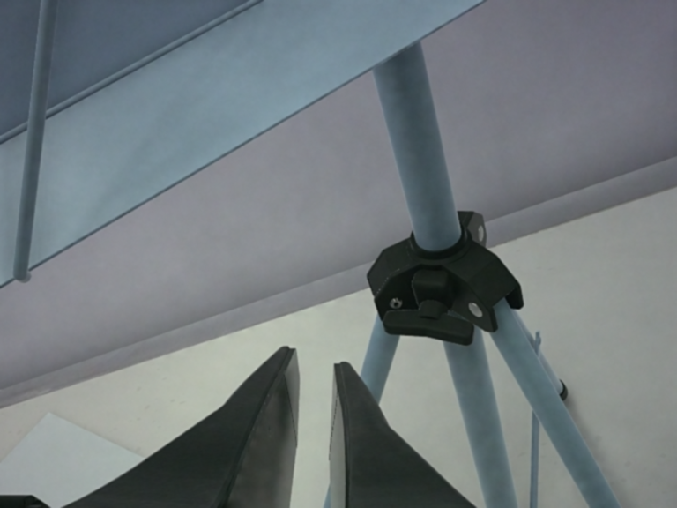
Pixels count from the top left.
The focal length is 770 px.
closer to camera (pixel (145, 465) vs pixel (27, 44))	pixel (145, 465)
pixel (19, 481) depth	0.692 m
pixel (580, 437) depth value	0.336 m
depth at pixel (553, 297)	0.692 m
d(pixel (115, 456), pixel (27, 44))	0.575 m
range offset pixel (255, 287) behind pixel (115, 456)	0.106 m
